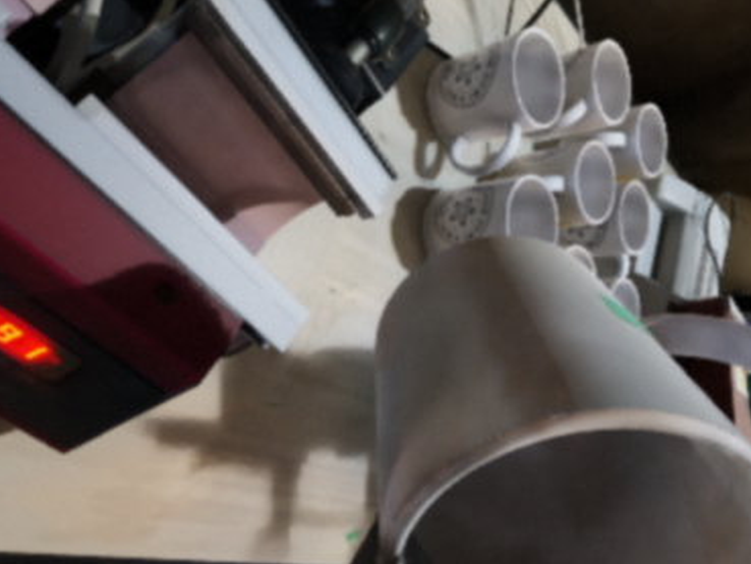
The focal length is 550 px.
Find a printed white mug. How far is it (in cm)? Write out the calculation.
Position in the image: (530, 90)
Edge pixels: (437, 129), (563, 77)
Apparent size = sqrt((563 - 437)**2 + (129 - 77)**2) = 136 px
Real size ~ 12.3 cm
Depth = focal length * real size / apparent size = 550 * 12.3 / 136 = 49.7 cm
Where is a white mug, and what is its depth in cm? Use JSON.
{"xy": [477, 448], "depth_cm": 9.9}
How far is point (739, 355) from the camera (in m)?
0.168
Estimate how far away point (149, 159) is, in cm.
21.3
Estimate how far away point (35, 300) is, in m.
0.201
